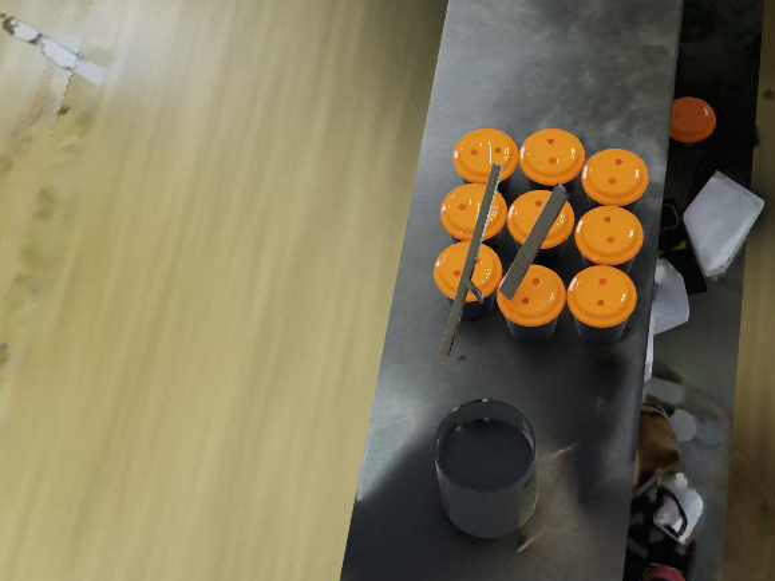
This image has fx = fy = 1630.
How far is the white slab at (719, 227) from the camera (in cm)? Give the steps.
Physical size ≈ 10.4 cm
Edges: (688, 207), (741, 242)
Size in pixels = sqrt((741 - 688)^2 + (242 - 207)^2) = 64 px
Depth = focal length * physical size / size in pixels = 1630 * 10.4 / 64 = 264.9 cm
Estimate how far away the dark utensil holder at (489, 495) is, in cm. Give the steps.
Physical size ≈ 12.1 cm
Edges: (436, 470), (536, 467)
Size in pixels = sqrt((536 - 436)^2 + (470 - 467)^2) = 100 px
Depth = focal length * physical size / size in pixels = 1630 * 12.1 / 100 = 197.2 cm
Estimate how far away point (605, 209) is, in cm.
216.5
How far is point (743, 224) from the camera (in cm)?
261.4
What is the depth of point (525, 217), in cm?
217.0
